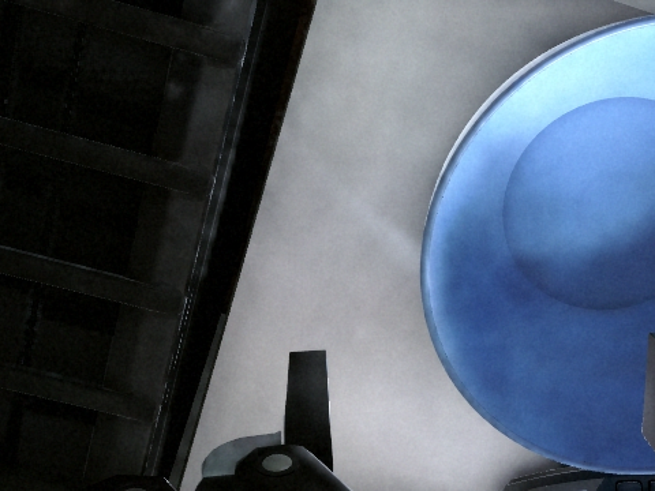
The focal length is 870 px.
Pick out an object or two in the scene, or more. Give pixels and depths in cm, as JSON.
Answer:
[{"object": "stove grate", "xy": [202, 59], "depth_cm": 30.9}]

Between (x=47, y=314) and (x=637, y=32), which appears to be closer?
(x=637, y=32)

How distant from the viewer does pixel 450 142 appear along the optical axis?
1.148 ft

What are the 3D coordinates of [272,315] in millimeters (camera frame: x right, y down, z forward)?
(-24, 31, 379)

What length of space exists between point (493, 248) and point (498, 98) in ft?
0.32

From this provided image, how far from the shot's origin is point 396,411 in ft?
1.30

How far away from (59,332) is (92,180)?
7.2cm

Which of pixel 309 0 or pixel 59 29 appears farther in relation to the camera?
pixel 309 0

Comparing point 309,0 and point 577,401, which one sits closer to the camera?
point 577,401

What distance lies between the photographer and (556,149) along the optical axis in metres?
0.35

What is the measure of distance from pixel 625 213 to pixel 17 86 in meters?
0.25

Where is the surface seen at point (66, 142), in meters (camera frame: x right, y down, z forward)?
(-0.094, -0.037, 0.318)

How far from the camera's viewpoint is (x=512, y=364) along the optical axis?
1.166 feet

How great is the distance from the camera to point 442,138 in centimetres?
34.9

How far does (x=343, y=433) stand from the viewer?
0.40 m

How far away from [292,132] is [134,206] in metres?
0.07

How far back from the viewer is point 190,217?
329 mm

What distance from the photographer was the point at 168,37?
0.997 feet
